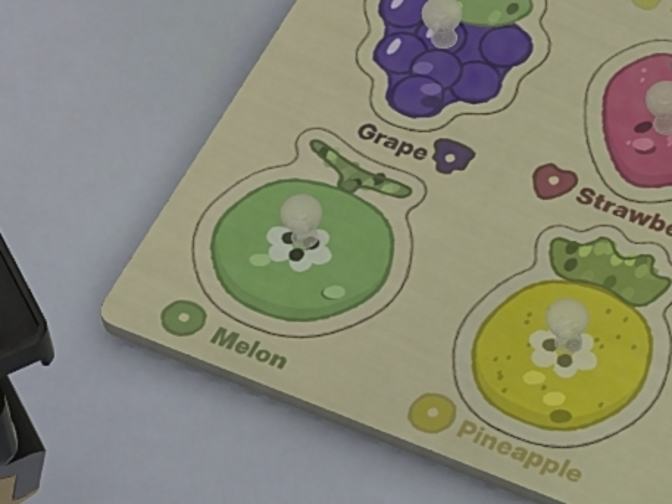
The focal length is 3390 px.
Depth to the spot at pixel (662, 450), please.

About 84.7 centimetres

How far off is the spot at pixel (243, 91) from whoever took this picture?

About 92.1 centimetres

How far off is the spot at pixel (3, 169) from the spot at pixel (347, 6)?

About 10.5 centimetres

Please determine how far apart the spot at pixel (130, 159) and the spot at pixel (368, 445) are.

About 11.4 centimetres

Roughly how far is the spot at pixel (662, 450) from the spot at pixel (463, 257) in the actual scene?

About 7.8 centimetres

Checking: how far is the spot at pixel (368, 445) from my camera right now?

About 86.2 centimetres

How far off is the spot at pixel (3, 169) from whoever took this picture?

About 92.1 centimetres

